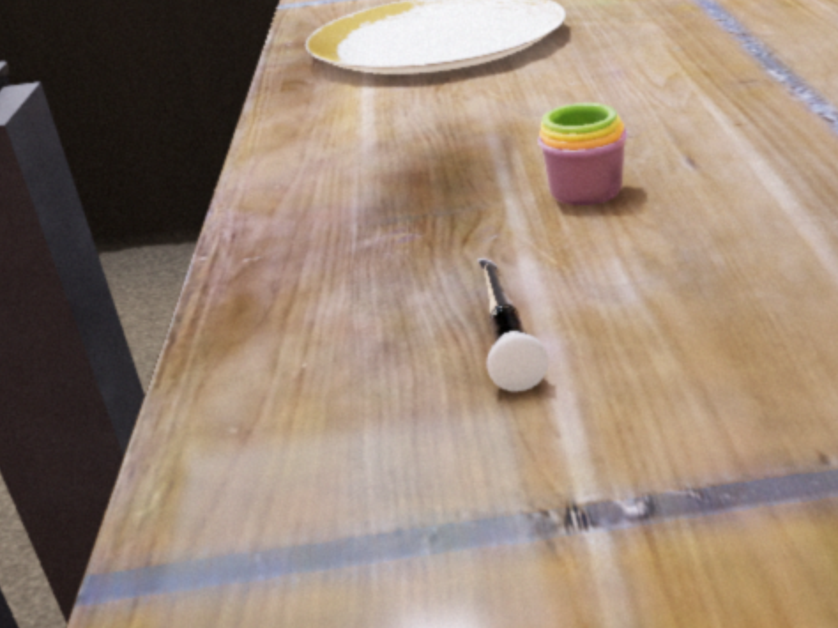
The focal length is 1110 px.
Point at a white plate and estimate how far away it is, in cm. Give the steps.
Position in the image: (411, 46)
Endpoints: (306, 47), (563, 19)
Apparent size = sqrt((563 - 306)^2 + (47 - 19)^2) = 259 px
Actual size: about 25.9 cm
Depth = focal length * actual size / apparent size = 1110 * 25.9 / 259 = 111.0 cm
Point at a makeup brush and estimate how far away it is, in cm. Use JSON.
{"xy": [513, 356], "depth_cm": 55.7}
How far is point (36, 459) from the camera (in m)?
1.26
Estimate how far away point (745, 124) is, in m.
0.85
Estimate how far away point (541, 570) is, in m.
0.45
